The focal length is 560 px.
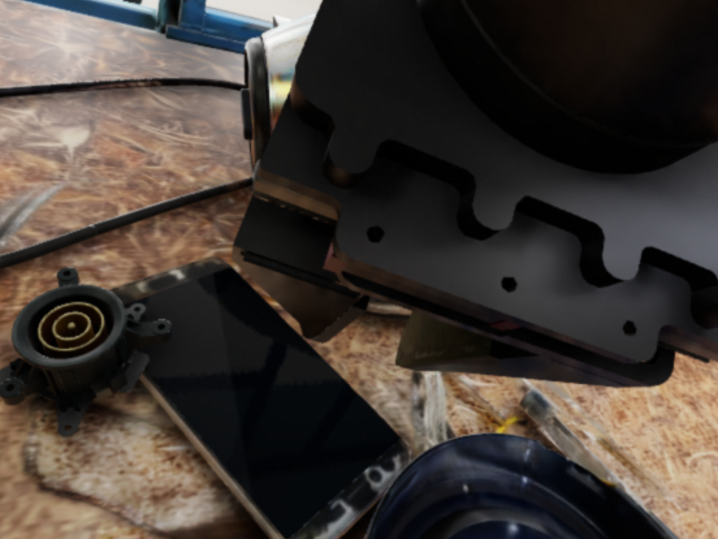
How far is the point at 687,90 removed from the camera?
2.21 inches

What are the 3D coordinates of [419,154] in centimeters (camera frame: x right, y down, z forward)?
(0.8, -1.5, 7.2)

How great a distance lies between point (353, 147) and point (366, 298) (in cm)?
3.9

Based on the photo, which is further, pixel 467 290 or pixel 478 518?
pixel 478 518

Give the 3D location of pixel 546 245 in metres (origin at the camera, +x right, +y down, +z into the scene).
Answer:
(0.027, -0.004, 0.079)

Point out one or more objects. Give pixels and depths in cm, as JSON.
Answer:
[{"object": "black kettle base connector", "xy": [60, 358], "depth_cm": 21.6}, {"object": "smartphone", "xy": [233, 409], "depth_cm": 23.7}]

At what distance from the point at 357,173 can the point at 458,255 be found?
0.060 feet

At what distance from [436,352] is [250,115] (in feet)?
0.787

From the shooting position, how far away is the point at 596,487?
0.251 m

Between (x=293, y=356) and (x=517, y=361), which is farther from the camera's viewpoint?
(x=293, y=356)

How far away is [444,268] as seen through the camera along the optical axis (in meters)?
0.075

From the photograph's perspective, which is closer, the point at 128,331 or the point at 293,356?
the point at 128,331

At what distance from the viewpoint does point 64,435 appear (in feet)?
0.703

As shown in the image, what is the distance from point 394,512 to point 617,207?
7.42 inches

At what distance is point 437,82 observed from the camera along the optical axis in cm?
7.4

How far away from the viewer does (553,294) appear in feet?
0.255

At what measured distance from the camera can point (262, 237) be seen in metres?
0.088

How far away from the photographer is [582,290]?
0.079 meters
